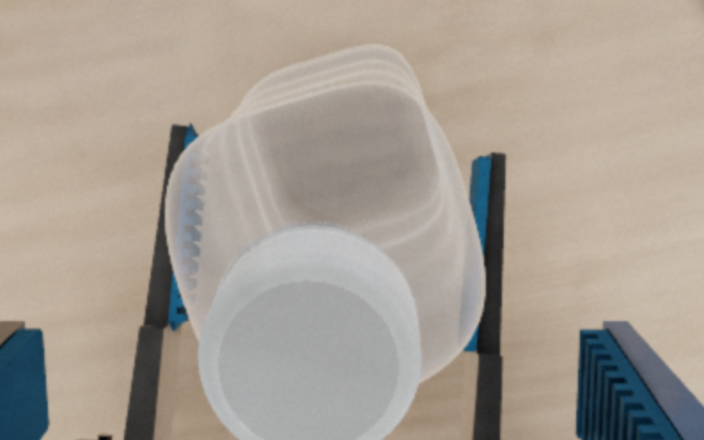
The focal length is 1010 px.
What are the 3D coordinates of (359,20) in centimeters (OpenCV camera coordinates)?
(0.2, -7.0, 35.4)

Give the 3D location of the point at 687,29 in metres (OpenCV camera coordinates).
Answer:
(0.118, -0.067, 0.352)

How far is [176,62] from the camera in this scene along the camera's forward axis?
35.9cm

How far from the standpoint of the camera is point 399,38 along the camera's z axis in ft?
1.164

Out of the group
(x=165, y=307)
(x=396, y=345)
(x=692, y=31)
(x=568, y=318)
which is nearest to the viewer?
(x=396, y=345)

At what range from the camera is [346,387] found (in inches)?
5.81

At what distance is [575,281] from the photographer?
0.374 m

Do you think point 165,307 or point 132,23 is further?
point 132,23

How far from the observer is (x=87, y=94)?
362 mm

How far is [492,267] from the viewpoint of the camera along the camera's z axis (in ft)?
0.822

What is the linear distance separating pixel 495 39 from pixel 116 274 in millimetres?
163

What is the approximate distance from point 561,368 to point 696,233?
70 millimetres

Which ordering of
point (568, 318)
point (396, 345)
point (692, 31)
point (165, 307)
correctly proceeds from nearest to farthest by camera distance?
point (396, 345), point (165, 307), point (692, 31), point (568, 318)

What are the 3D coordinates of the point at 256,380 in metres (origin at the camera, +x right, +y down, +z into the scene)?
(-0.014, 0.023, 0.148)

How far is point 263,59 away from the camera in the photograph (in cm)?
35.8

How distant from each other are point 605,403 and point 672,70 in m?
0.251

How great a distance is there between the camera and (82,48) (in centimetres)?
35.8

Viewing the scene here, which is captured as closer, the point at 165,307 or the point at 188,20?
the point at 165,307

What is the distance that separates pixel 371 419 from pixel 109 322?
9.88 inches

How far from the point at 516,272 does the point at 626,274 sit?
0.133 ft

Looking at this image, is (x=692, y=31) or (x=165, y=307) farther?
(x=692, y=31)

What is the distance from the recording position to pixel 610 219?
1.207 ft

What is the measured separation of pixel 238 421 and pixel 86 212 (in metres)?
0.239
